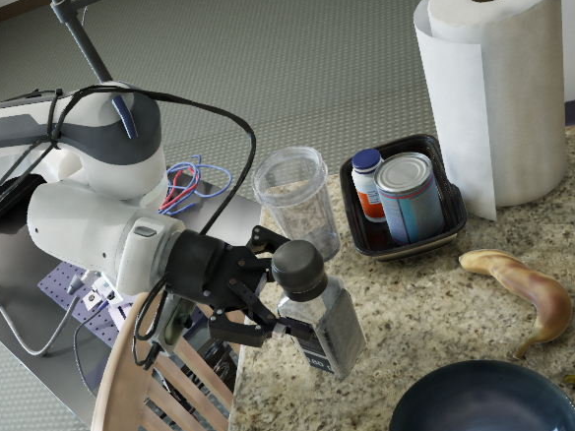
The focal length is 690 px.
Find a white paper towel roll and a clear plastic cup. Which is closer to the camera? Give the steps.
White paper towel roll: at (477, 28), depth ≈ 75.8 cm
Clear plastic cup: at (286, 188), depth ≈ 100.1 cm
Depths: 75.8 < 100.1
Closer to the camera: white paper towel roll
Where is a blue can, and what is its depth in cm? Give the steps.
Position in the image: (413, 217)
Edge pixels: (383, 205), (437, 188)
Span in pixels = √((437 - 383)² + (205 - 188)²) = 57 px
Actual span ≈ 7.1 cm
Depth = focal length × actual span / span in pixels = 690 × 7.1 / 57 = 85.9 cm
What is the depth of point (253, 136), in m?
0.77
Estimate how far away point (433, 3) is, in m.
0.82
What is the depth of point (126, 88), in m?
0.74
